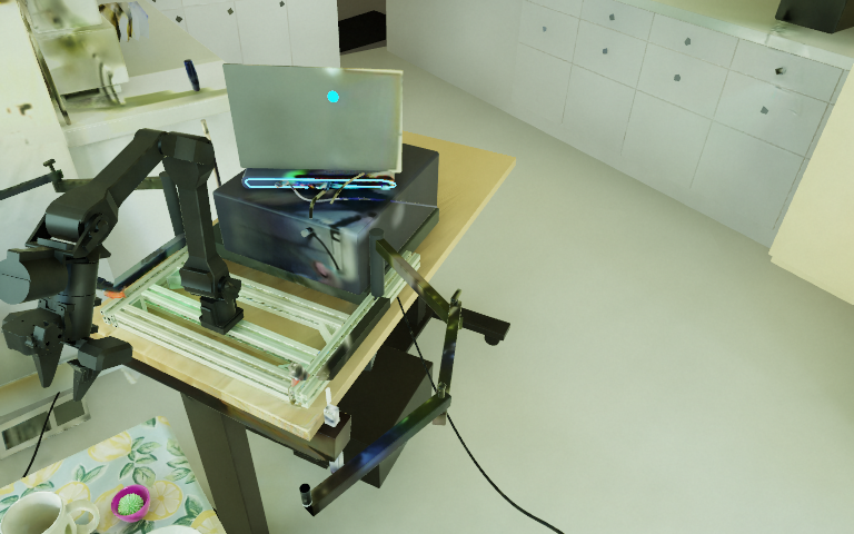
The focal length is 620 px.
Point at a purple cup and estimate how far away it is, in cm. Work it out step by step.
Pixel: (139, 515)
Edges: (111, 503), (150, 503)
Span in pixels = 150 - 111 = 39 px
True span ~ 6.4 cm
Depth = focal length * true span / span in pixels = 620 * 6.4 / 39 = 101.7 cm
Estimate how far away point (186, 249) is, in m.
1.48
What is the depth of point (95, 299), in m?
0.88
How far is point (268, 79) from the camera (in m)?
1.25
